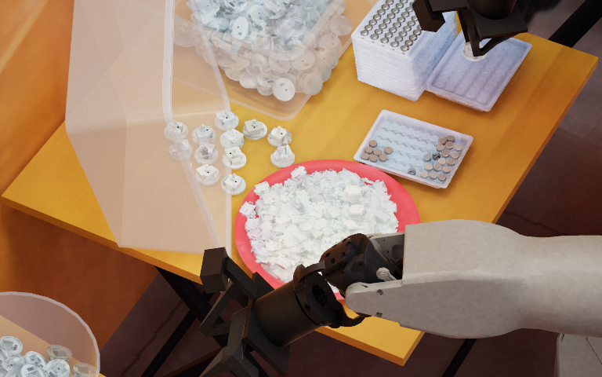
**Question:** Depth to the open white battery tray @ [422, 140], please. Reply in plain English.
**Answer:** Around 9.9 feet.

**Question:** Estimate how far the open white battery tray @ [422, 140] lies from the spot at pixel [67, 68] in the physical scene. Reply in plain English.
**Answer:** Best guess: 1.6 feet.

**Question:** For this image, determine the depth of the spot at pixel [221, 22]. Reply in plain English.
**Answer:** Somewhere near 10.3 feet.

